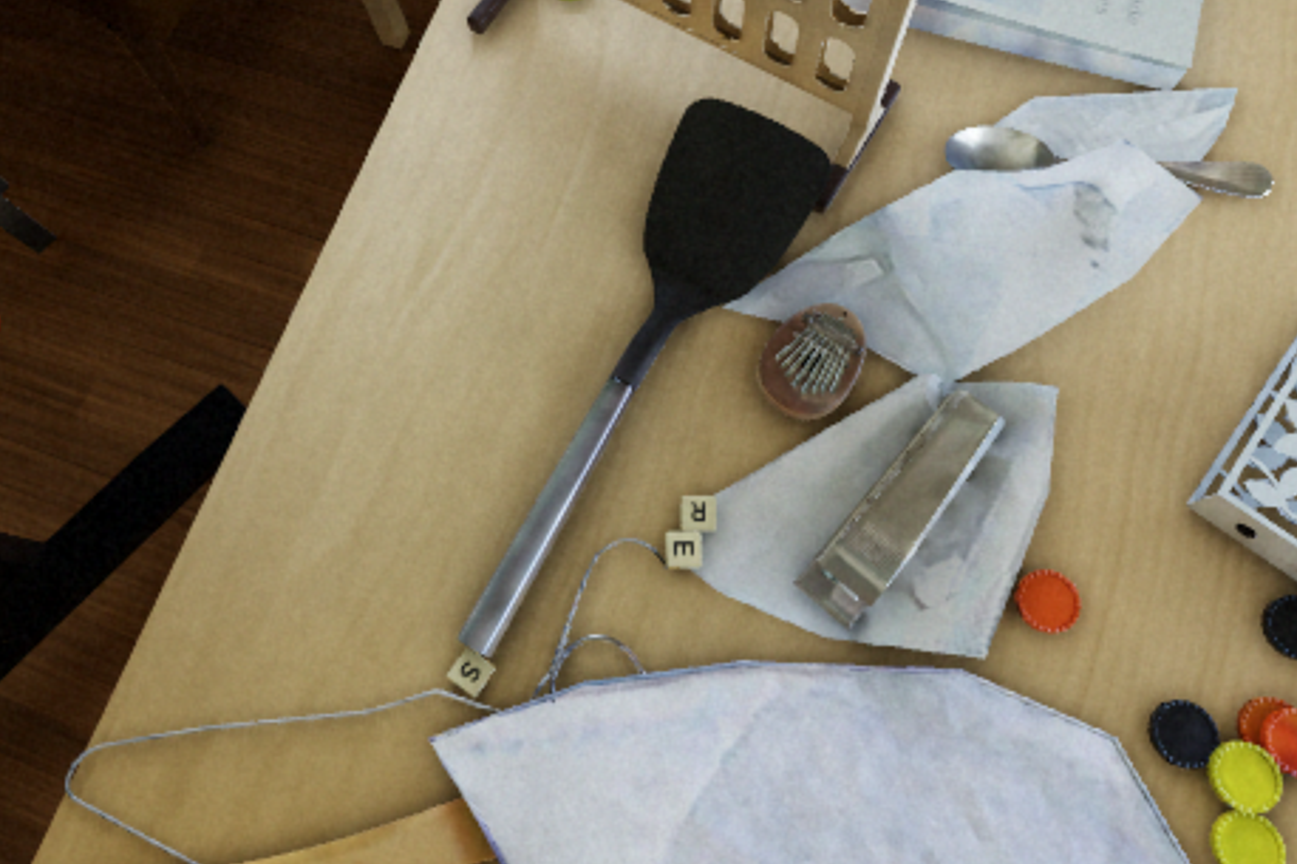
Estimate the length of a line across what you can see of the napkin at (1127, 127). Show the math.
Real size ≈ 11.7 cm
Endpoints: (1029, 133), (1225, 123)
Size in pixels = √((1225 - 1029)² + (133 - 123)²) = 196 px
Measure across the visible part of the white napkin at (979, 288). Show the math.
Real size ≈ 11.2 cm
Endpoints: (927, 184), (1010, 351)
Size in pixels = √((1010 - 927)² + (351 - 184)²) = 186 px
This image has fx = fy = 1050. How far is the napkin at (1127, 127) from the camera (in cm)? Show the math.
Depth = focal length × real size / size in pixels = 1050 × 11.7 / 196 = 62.7 cm
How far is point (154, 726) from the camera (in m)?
0.566
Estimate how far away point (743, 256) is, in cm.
61.9
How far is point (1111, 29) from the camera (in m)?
0.643
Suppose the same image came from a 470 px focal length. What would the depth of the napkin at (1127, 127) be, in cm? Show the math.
Depth = focal length × real size / size in pixels = 470 × 11.7 / 196 = 28.1 cm
